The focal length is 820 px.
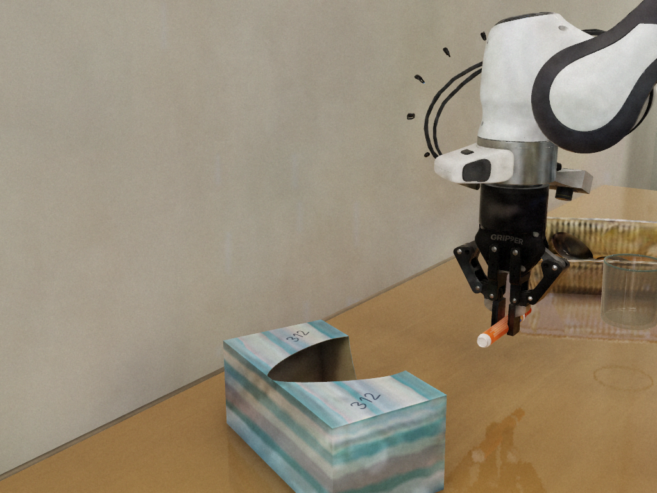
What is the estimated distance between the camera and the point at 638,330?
113.7 centimetres

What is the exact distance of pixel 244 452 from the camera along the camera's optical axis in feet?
2.71

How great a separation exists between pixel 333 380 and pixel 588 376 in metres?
0.32

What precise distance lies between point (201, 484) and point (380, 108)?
685 millimetres

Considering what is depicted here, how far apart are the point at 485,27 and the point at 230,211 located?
2.366 ft

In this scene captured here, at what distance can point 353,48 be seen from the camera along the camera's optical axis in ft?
3.87

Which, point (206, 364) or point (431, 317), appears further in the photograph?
point (431, 317)

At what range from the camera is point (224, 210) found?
3.323ft

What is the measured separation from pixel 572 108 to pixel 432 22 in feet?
2.11

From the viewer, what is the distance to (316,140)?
114.2cm

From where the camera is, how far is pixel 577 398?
936 mm

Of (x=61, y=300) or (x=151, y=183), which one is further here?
(x=151, y=183)

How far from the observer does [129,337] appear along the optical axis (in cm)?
91.9

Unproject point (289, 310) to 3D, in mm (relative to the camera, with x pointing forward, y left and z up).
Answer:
(1152, 55, -89)

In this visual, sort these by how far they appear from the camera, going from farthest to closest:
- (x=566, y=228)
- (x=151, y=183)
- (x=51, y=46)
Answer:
(x=566, y=228)
(x=151, y=183)
(x=51, y=46)

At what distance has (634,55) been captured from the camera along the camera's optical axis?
733 millimetres

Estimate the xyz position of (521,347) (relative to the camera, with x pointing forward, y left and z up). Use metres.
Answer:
(1.081, -0.254, -0.133)
